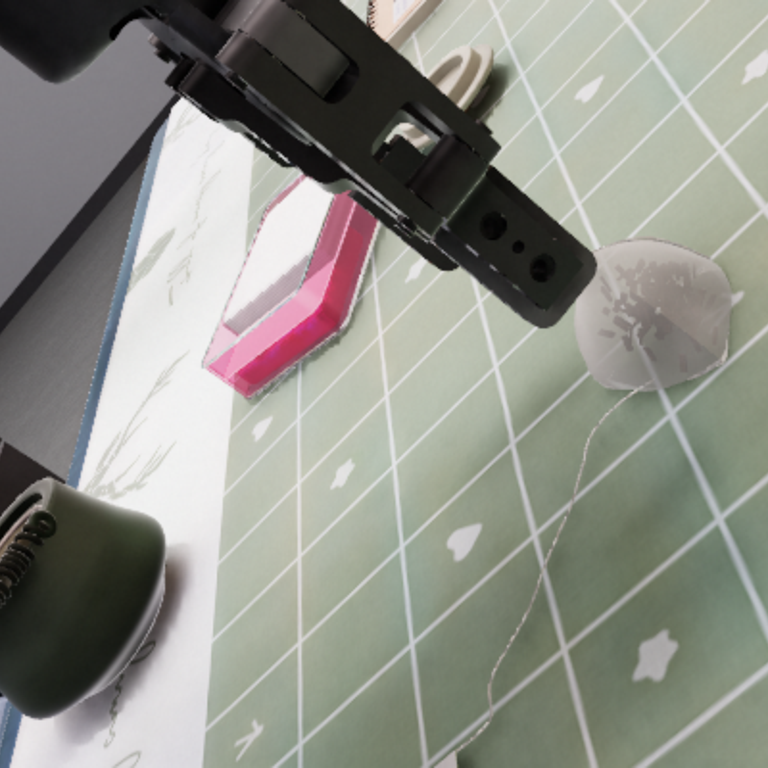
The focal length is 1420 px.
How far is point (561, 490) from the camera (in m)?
0.391
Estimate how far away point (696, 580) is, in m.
0.322
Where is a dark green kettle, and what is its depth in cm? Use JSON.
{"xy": [89, 601], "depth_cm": 55.2}
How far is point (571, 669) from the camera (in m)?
0.340
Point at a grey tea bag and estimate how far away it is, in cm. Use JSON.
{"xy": [663, 335], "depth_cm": 36.6}
